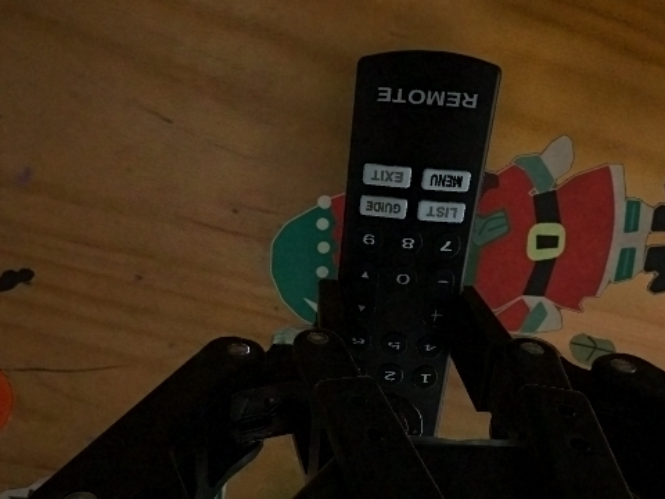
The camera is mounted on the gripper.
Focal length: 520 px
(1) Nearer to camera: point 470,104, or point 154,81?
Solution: Point 470,104
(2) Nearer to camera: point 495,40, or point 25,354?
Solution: Point 495,40
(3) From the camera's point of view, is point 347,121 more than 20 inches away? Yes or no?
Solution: No
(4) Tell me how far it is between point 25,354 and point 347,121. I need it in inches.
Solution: About 6.5 inches
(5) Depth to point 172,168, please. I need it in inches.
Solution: About 7.6 inches
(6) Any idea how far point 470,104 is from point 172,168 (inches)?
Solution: About 4.3 inches
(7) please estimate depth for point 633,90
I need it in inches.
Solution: About 7.5 inches
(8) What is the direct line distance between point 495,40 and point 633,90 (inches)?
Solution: About 2.1 inches
